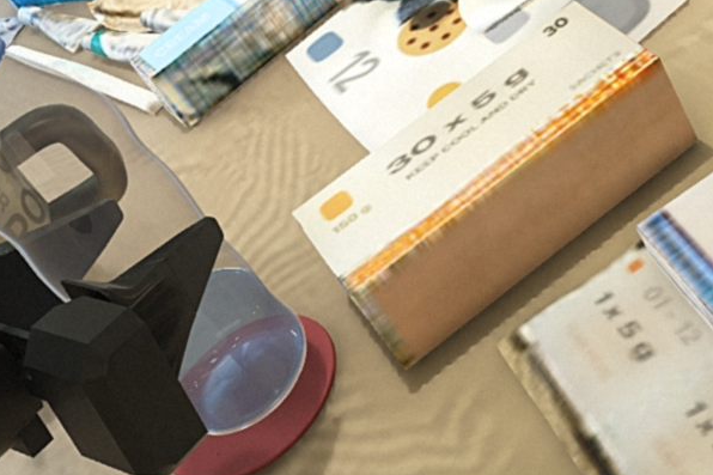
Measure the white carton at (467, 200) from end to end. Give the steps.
Physical size ≈ 16.4 cm
Edge pixels: (347, 292), (658, 57)
Apparent size = √((658 − 347)² + (292 − 57)²) = 390 px
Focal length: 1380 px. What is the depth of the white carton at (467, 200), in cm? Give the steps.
Distance from the camera = focal length × physical size / apparent size = 1380 × 16.4 / 390 = 58.0 cm
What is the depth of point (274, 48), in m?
0.84
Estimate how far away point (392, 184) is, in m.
0.60
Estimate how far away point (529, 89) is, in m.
0.61
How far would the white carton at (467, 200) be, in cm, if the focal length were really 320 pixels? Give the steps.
Distance from the camera = focal length × physical size / apparent size = 320 × 16.4 / 390 = 13.5 cm
